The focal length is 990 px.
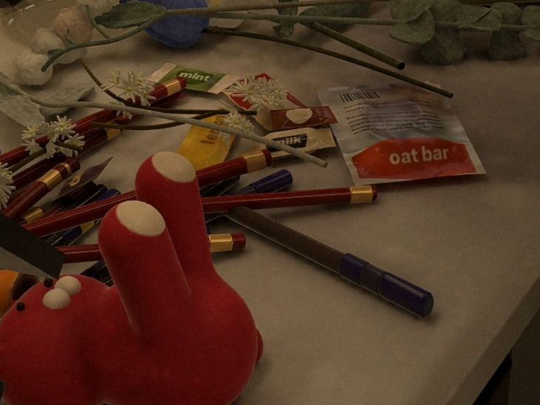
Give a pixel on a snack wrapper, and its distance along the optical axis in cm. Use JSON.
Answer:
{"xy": [391, 134], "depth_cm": 53.6}

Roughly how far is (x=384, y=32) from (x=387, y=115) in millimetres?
141

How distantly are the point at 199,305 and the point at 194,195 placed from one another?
4.0 centimetres

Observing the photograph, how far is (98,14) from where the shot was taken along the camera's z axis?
0.644m

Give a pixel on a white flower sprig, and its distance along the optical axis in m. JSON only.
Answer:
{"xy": [274, 89], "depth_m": 0.549}

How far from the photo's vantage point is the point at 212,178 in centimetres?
49.6

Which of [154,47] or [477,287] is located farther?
[154,47]

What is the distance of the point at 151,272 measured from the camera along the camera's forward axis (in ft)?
1.064

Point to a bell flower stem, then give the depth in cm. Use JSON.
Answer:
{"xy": [77, 26], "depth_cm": 64.1}

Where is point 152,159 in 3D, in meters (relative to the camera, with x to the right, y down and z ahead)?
(-0.042, -0.016, 0.356)

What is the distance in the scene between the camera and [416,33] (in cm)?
61.8

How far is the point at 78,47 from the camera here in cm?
61.6

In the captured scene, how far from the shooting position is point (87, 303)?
1.216 ft

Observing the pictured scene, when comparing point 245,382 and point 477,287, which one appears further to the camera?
point 477,287

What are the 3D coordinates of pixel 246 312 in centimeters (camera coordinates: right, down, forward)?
(-0.9, 4.1, 36.6)

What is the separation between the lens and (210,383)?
350 mm

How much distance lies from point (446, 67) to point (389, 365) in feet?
0.926

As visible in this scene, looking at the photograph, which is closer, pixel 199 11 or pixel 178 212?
pixel 178 212

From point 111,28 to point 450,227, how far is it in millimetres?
293

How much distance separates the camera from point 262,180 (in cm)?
50.5
